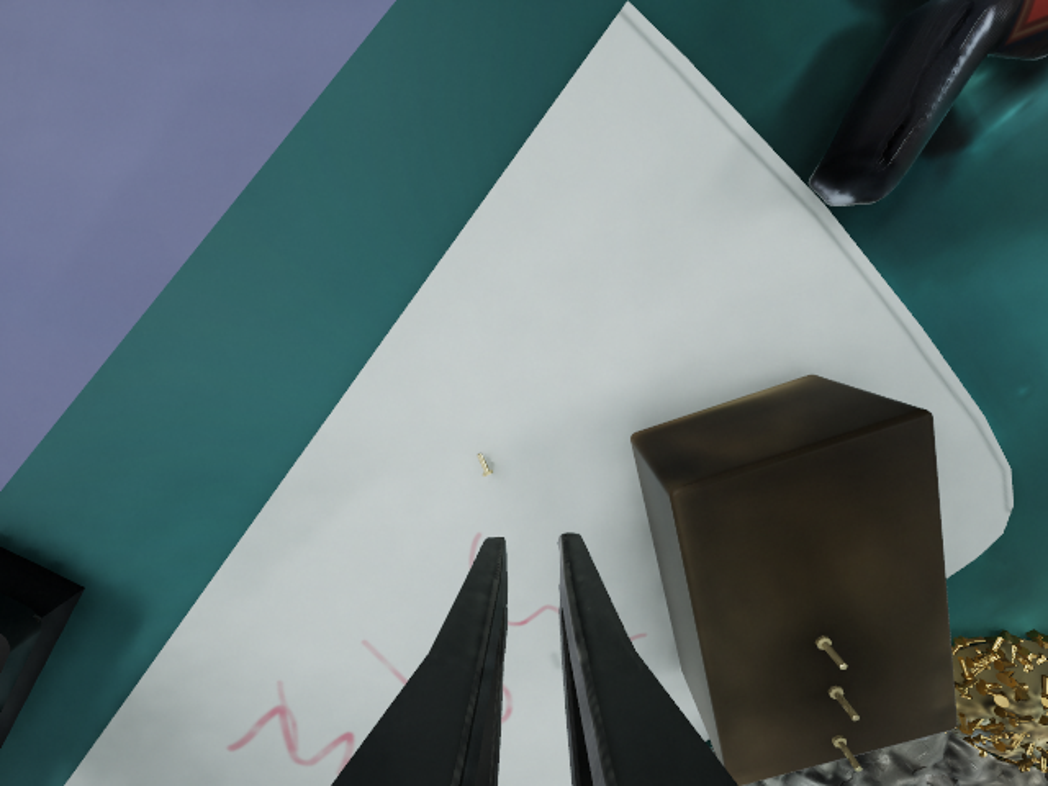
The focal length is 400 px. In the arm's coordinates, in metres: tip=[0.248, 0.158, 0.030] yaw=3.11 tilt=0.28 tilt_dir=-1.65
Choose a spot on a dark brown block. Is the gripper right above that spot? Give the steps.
Dark brown block: pixel (768, 514)
Where the gripper would land: (529, 447)
Offset right in the picture ~ 0.068 m
Offset up in the picture ~ -0.003 m
Picture right, in the arm's axes = (cos(yaw), sin(yaw)) = (cos(3.11), sin(3.11)) = (-1.000, 0.032)
Picture up, in the arm's axes = (-sin(yaw), cos(yaw)) = (-0.032, -1.000)
Move = offset right * picture right + offset up * picture up = 0.068 * (-1.000, 0.032) + (-0.003) * (-0.032, -1.000) = (-0.068, 0.005) m
Goal = tip + move = (0.248, 0.158) + (-0.068, 0.005) = (0.180, 0.163) m
Distance to move = sqrt((-0.068)**2 + 0.005**2) = 0.068 m
Lined up (within 0.02 m)? 0.068 >= 0.02, so no
